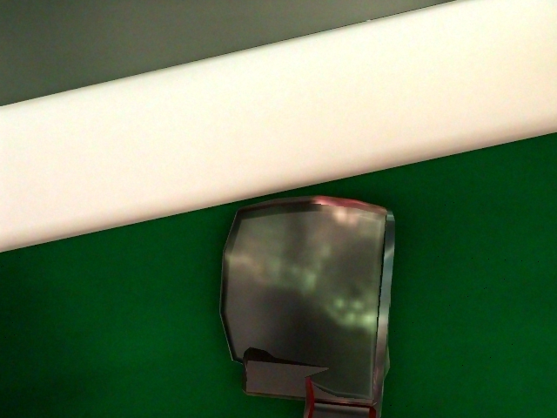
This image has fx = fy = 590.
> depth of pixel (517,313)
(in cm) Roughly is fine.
18 centimetres
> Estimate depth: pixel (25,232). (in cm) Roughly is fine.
17 centimetres
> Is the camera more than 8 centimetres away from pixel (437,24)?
yes
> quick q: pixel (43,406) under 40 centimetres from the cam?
yes
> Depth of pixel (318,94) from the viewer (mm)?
159 millimetres
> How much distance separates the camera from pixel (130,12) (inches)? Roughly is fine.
6 inches
